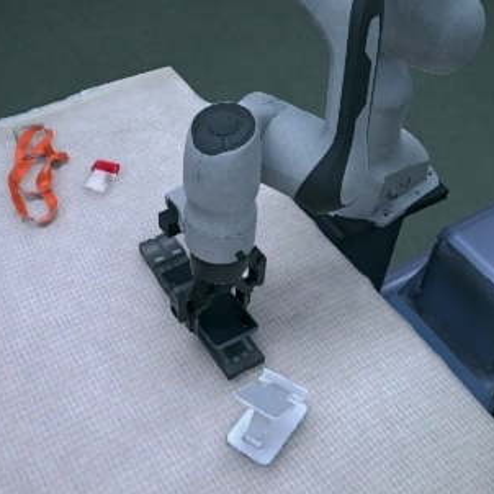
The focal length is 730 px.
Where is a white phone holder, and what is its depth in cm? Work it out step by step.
Pixel: (255, 440)
Edges: (238, 451), (286, 379)
Apparent size = sqrt((286 - 238)^2 + (451 - 379)^2) = 87 px
Real size ≈ 11.3 cm
Distance = focal length * real size / apparent size = 730 * 11.3 / 87 = 94.8 cm
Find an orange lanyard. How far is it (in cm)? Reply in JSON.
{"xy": [20, 149], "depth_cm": 127.4}
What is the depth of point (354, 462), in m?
0.946
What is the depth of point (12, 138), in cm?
131.6
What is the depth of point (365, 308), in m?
1.098
